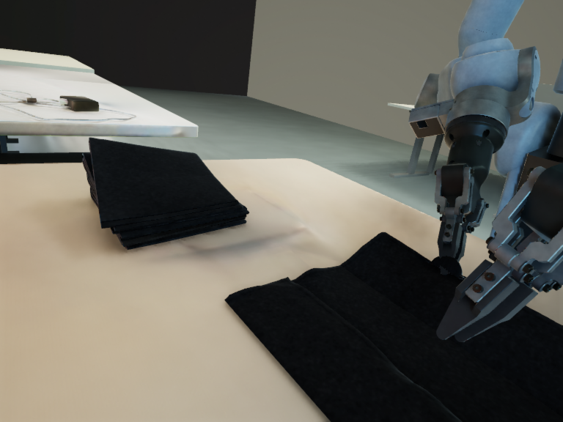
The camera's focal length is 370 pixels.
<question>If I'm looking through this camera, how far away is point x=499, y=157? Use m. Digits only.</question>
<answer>0.66</answer>
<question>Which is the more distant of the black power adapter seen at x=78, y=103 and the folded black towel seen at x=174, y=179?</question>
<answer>black power adapter</answer>
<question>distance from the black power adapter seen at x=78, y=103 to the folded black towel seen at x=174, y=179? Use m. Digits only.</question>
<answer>0.75</answer>
